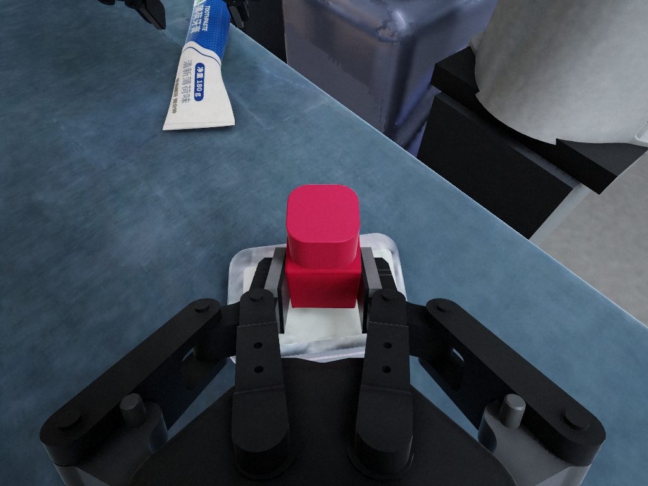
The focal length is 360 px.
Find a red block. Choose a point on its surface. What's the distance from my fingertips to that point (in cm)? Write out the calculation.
Where the fingertips would meet: at (323, 271), depth ≈ 17.0 cm
Red block: at (336, 278), depth ≈ 15.2 cm
Ahead = object depth − fingertip depth = 15.2 − 17.0 = -1.8 cm
Right of the fingertips ≈ 0.6 cm
Down from the fingertips ≈ 0.2 cm
Straight-line distance = √(ahead² + right² + down²) = √((-1.8)² + 0.6² + 0.2²) = 1.9 cm
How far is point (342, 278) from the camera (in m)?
0.152
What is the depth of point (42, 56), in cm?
36.1
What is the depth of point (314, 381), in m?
0.099
